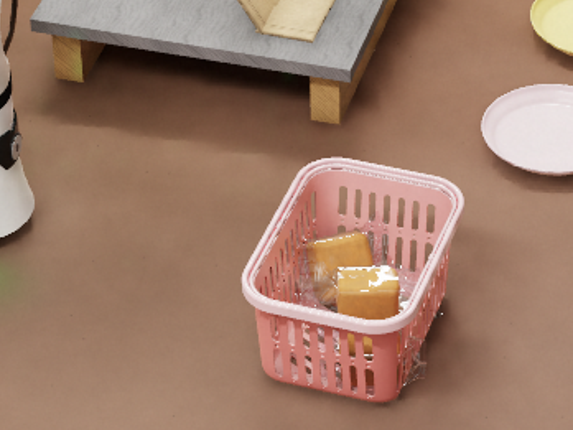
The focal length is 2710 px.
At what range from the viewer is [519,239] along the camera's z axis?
133.81 inches

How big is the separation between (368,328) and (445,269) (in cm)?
24.7

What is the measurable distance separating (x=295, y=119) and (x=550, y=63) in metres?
0.369

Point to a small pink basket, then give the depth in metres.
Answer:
[328, 218], 3.322 metres

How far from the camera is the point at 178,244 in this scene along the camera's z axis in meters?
3.404

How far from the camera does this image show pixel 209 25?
358.6 cm

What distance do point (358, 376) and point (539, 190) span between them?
469 mm

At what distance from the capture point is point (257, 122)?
11.802 ft

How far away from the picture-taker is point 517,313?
3289 millimetres

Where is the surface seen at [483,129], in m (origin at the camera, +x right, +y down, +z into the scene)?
(0.257, -0.112, 3.539)

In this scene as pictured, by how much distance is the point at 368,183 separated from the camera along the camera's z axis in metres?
3.283

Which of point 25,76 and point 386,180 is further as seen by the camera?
point 25,76

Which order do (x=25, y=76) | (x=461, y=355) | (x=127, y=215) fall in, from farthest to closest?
(x=25, y=76) → (x=127, y=215) → (x=461, y=355)

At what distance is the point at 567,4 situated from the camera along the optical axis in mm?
3791

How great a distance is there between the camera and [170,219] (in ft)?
11.293

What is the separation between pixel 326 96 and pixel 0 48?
1.709 ft

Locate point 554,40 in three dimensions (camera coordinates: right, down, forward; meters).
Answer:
(0.369, -0.241, 3.724)
